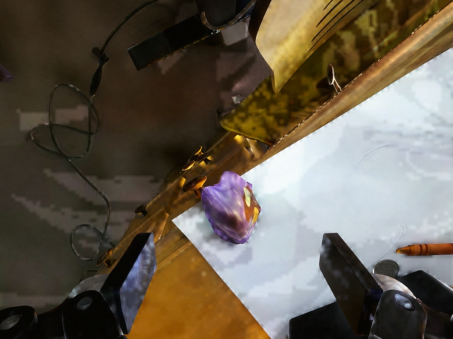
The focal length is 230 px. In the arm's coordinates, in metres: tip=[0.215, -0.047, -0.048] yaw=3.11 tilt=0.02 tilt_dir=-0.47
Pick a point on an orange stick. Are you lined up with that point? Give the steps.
Orange stick: at (433, 248)
Going straight down, the gripper lands at: (235, 199)
Gap right in the picture ≈ 0.184 m
Gap up in the picture ≈ -0.058 m
Picture right, in the arm's axes = (cos(yaw), sin(yaw)) = (cos(3.11), sin(3.11)) = (-1.000, 0.032)
Picture up, in the arm's axes = (-sin(yaw), cos(yaw)) = (-0.032, -1.000)
Move = gap right · picture right + gap up · picture up = 0.184 · (-1.000, 0.032) + (-0.058) · (-0.032, -1.000) = (-0.182, 0.064) m
New position = tip + move = (0.215, -0.047) + (-0.182, 0.064) = (0.033, 0.017) m
Distance to move = √((-0.182)² + 0.064²) = 0.193 m
Lined up (within 0.02 m)? 0.193 ≥ 0.02, so no
